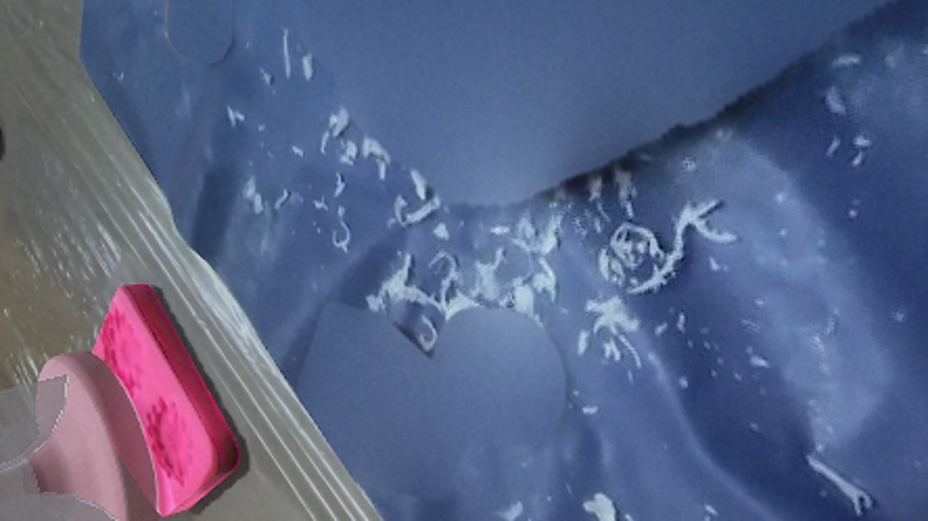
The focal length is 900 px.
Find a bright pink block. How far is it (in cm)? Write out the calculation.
Location: (134, 356)
Edge pixels: (119, 286), (204, 495)
Size in the image = √((204 − 119)² + (495 − 286)²) = 226 px
Physical size ≈ 8.5 cm
Distance from the camera = focal length × physical size ÷ size in the image = 900 × 8.5 ÷ 226 = 33.8 cm
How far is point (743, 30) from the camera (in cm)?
17.4
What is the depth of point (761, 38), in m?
0.172
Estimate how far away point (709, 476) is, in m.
0.190
